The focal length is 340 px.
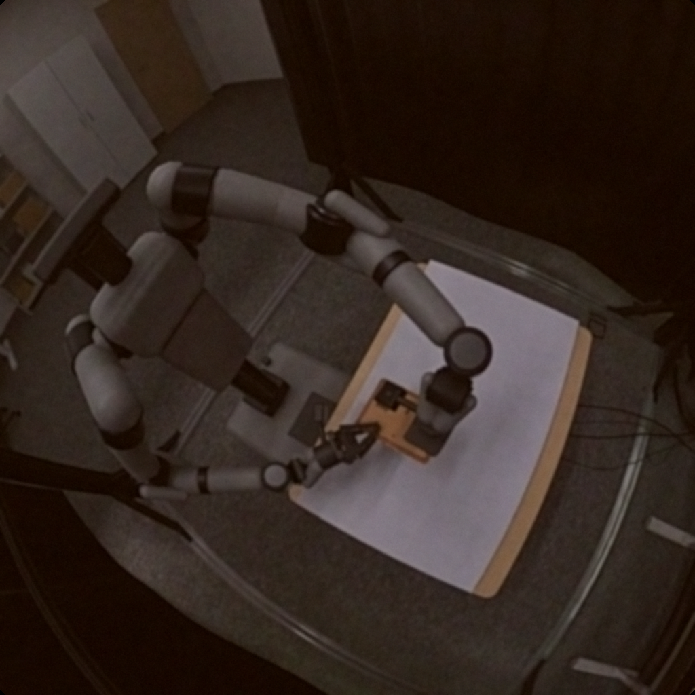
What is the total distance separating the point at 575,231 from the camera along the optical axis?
4.817 feet

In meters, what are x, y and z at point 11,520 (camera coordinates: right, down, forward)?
(-0.944, 0.486, 0.510)

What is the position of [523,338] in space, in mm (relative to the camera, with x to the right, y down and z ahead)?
(488, -25, 844)

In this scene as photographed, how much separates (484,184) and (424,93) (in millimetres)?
586

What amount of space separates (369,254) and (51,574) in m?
1.86

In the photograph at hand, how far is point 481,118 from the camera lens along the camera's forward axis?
1228mm

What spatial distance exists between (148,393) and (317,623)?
1.51 metres

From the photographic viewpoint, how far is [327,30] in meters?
1.16

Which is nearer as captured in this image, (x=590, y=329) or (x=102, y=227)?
(x=102, y=227)

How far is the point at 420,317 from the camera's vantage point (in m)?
0.43

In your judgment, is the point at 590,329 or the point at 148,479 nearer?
the point at 148,479

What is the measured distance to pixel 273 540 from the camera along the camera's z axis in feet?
4.24

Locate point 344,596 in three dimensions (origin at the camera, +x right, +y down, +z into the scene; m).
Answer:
(-0.013, 1.046, 1.145)

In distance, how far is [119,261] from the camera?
432mm

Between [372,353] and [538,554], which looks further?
[538,554]

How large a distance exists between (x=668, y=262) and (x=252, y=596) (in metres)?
2.56

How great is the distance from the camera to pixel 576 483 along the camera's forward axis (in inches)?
45.28

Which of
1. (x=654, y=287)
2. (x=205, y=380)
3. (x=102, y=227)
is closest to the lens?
(x=102, y=227)

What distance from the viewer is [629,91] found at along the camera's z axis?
0.70 metres

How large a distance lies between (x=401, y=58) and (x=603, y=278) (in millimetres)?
1597

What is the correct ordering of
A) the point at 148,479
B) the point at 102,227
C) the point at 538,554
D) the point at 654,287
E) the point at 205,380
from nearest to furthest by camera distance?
the point at 102,227 < the point at 148,479 < the point at 205,380 < the point at 538,554 < the point at 654,287

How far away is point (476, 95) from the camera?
113.4cm

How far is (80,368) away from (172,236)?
27.0 cm
